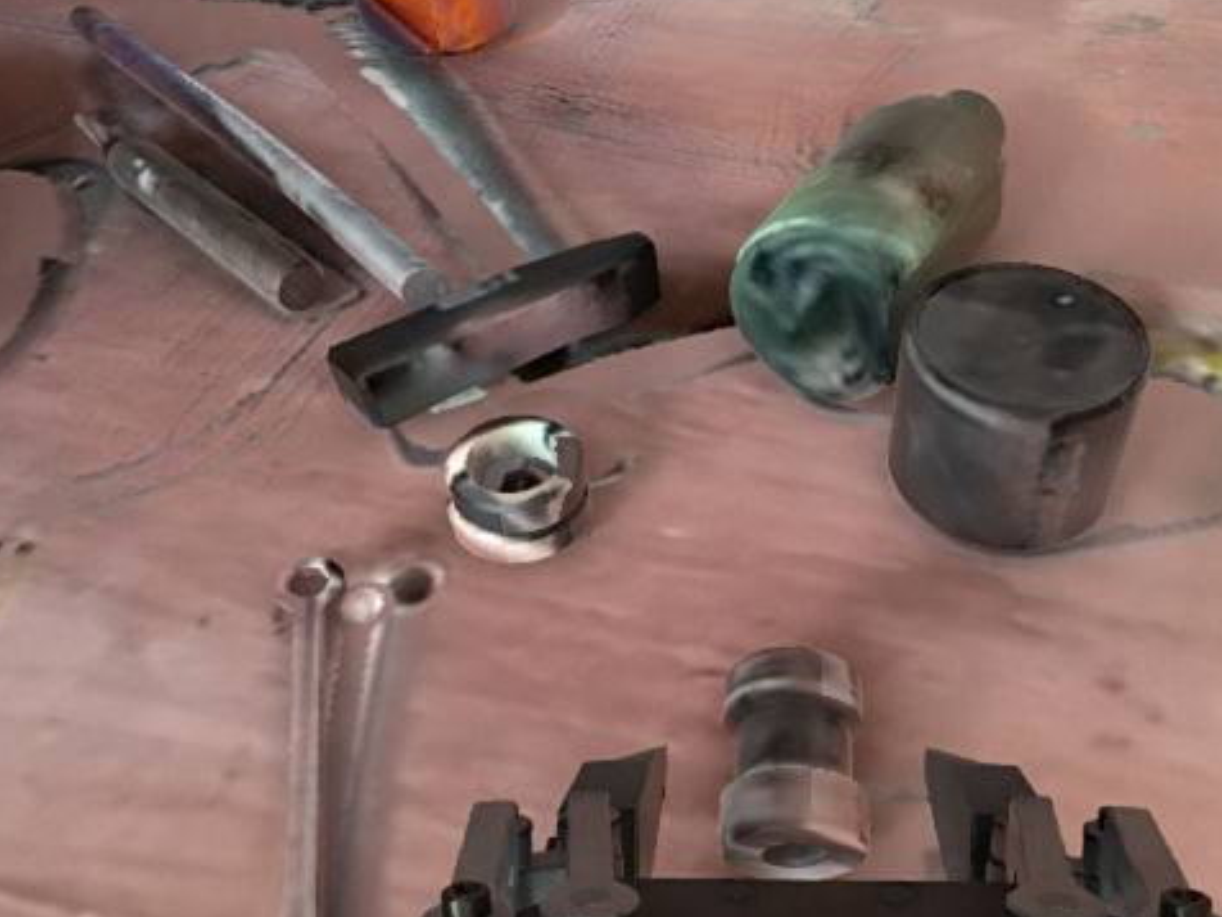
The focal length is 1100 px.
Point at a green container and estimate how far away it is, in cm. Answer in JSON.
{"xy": [940, 163], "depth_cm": 34.1}
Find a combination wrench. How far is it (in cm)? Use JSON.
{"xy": [304, 895], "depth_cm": 24.4}
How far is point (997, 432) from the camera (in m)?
0.278
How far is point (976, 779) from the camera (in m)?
0.191
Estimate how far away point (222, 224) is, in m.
0.376
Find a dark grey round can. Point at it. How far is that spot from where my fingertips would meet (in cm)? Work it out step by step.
Where the fingertips would meet: at (793, 753), depth ≈ 23.6 cm
Dark grey round can: at (935, 468), depth ≈ 30.0 cm
Ahead = object depth − fingertip depth = 30.0 − 23.6 = 6.4 cm
Right of the fingertips ≈ 4.1 cm
Down from the fingertips ≈ -6.8 cm
Total distance = √(ahead² + right² + down²) = √(6.4² + 4.1² + (-6.8)²) = 10.2 cm
